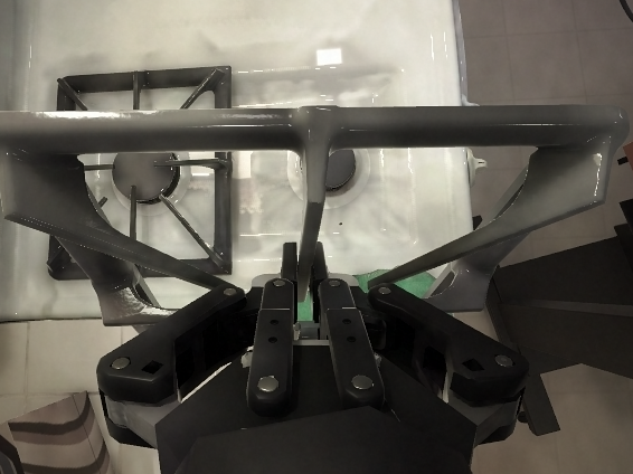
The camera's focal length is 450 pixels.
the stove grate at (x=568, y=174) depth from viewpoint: 0.171 meters
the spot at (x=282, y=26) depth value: 0.562 meters
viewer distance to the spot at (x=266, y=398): 0.117 meters
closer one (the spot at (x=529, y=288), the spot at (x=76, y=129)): The spot at (x=76, y=129)
